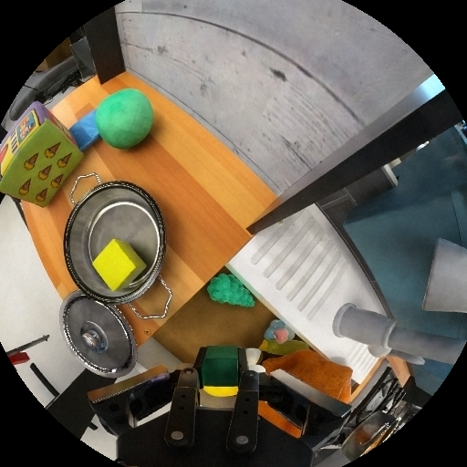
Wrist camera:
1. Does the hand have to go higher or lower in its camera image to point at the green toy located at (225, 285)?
up
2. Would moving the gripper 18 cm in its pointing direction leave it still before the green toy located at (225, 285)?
no
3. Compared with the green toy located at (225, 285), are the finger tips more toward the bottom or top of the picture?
bottom
